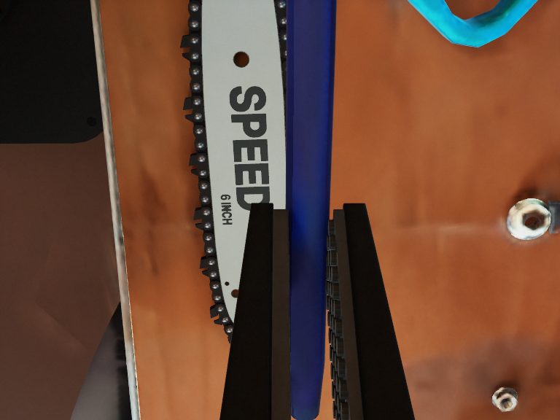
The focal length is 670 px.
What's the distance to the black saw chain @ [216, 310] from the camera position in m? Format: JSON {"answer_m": 0.313}
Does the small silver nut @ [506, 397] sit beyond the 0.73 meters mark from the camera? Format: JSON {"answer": false}
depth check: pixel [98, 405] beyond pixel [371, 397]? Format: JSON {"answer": true}
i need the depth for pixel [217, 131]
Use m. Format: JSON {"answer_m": 0.279}
